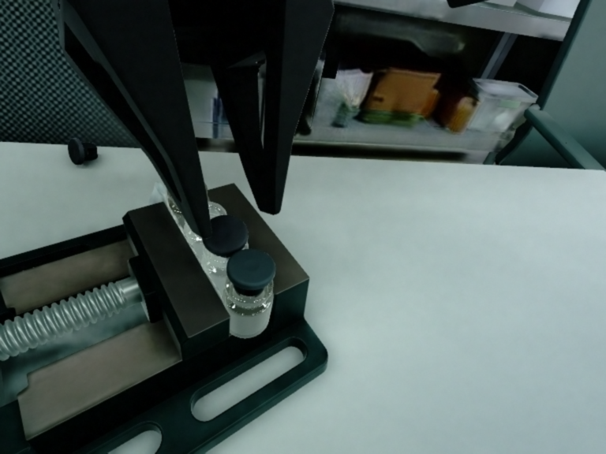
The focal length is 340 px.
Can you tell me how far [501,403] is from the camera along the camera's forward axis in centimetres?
17.8

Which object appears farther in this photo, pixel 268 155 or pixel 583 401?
pixel 583 401

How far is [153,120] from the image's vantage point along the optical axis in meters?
0.091

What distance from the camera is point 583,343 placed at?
0.215 meters

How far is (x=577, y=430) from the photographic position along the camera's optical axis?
17.4cm

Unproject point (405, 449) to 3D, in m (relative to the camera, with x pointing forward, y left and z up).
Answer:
(0.154, -0.047, -0.102)

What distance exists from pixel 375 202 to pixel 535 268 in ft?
0.423

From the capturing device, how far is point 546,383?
0.624 feet

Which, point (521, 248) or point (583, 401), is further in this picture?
point (521, 248)

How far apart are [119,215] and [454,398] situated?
22.6cm

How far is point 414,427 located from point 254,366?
3.23 inches

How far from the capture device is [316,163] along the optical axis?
11.98 inches

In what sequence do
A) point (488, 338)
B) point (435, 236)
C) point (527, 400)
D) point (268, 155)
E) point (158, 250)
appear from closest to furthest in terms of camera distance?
point (268, 155)
point (158, 250)
point (527, 400)
point (488, 338)
point (435, 236)

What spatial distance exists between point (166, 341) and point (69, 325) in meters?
0.037

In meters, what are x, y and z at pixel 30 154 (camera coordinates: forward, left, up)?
(0.249, 0.200, 0.054)

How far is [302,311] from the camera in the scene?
6.97 inches

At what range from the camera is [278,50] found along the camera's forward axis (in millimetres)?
105
